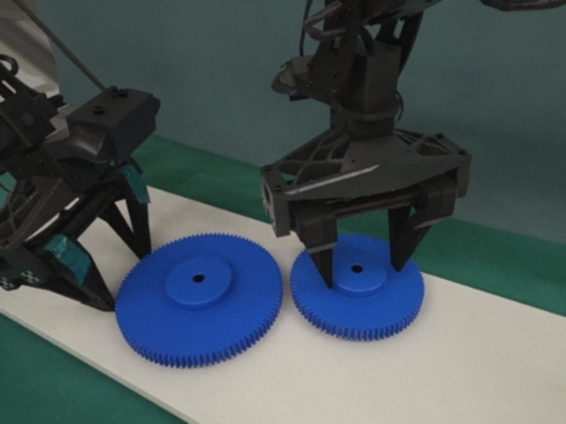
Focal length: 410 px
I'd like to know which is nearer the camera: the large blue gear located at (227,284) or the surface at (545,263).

The large blue gear located at (227,284)

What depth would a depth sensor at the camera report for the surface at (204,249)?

16.1 inches

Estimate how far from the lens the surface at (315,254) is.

12.3 inches

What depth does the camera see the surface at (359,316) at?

13.2 inches

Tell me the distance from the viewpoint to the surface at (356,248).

15.8 inches

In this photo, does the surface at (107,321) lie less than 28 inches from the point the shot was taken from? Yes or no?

Yes

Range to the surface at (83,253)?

12.4 inches

